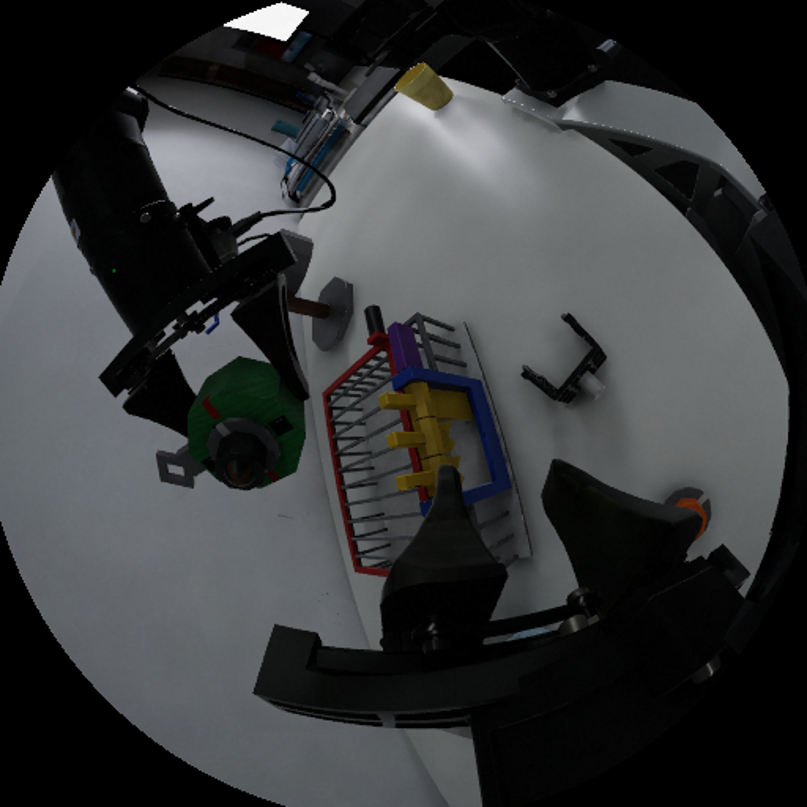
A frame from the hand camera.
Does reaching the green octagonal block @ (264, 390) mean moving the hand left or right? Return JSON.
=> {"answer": "left"}
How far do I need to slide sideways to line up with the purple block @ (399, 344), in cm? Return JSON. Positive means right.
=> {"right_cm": -4.5}
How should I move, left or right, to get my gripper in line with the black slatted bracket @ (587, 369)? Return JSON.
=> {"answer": "right"}
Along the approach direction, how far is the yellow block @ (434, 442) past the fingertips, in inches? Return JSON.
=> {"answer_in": 2.8}
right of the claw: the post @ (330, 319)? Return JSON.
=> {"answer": false}
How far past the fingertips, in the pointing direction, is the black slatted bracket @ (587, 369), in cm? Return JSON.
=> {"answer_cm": 6.9}
